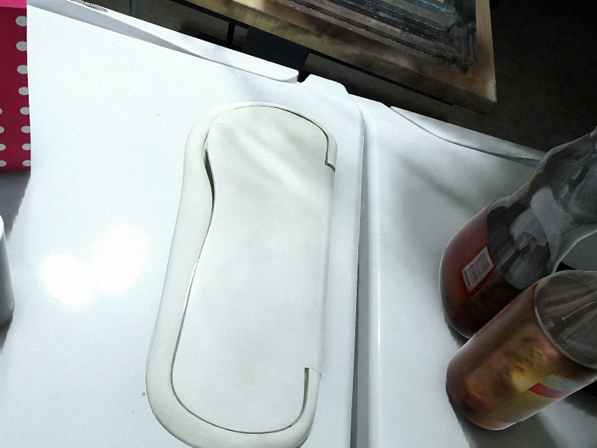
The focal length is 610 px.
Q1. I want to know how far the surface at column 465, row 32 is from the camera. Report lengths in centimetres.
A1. 92.3 centimeters, roughly.

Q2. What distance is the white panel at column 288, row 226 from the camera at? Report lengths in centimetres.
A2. About 49.4 centimeters from the camera.

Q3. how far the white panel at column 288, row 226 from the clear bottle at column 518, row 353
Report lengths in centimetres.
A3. 19.8 centimeters

